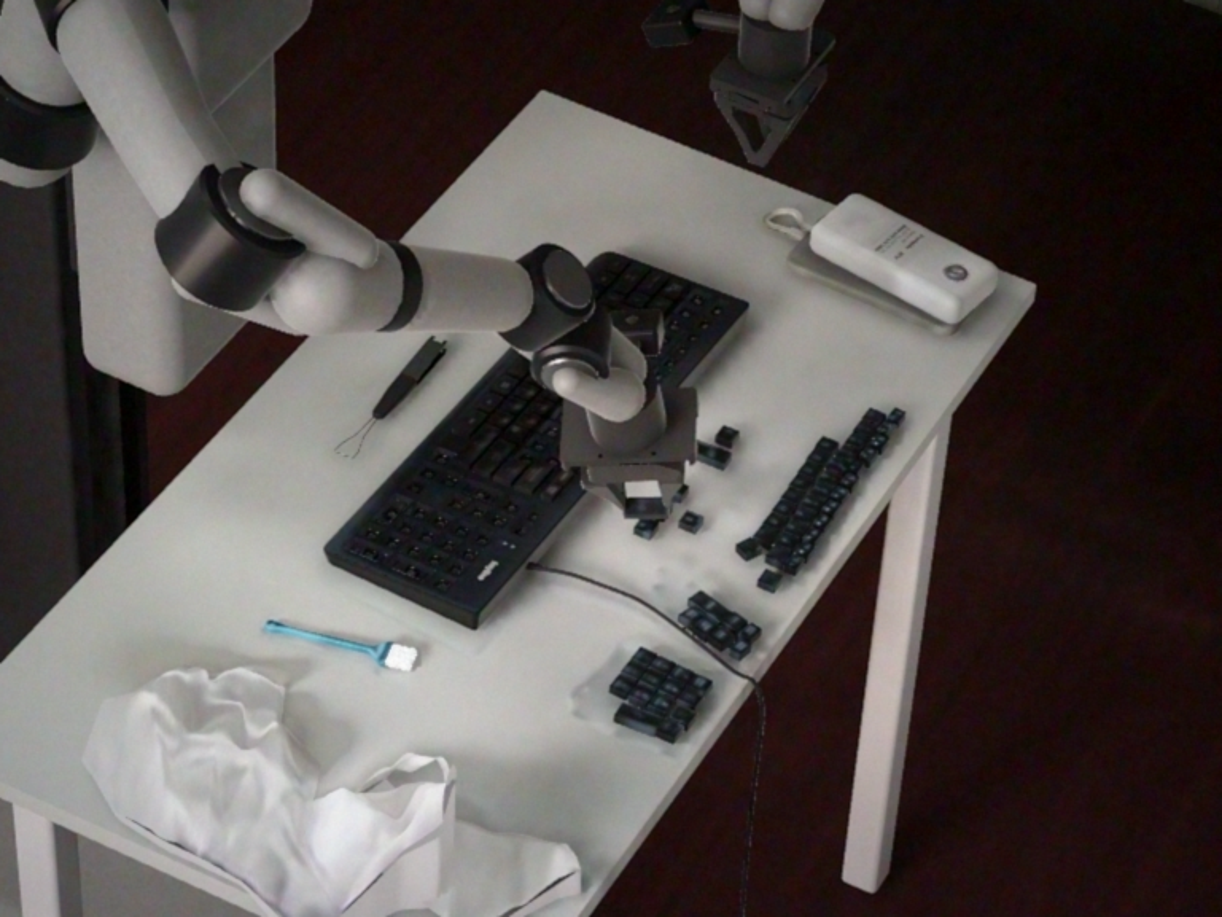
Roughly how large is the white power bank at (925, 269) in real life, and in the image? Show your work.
Actual span ~ 15.3 cm
Edge pixels: (824, 216), (983, 300)
Apparent span = sqrt((983 - 824)**2 + (300 - 216)**2) = 180 px
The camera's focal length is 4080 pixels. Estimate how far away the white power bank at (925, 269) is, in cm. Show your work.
Distance from the camera = focal length * actual span / apparent span = 4080 * 15.3 / 180 = 346.8 cm
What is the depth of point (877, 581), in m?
4.19
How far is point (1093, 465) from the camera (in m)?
4.33
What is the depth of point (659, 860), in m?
3.90
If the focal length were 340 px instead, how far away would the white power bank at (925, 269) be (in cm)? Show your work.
Distance from the camera = focal length * actual span / apparent span = 340 * 15.3 / 180 = 28.9 cm
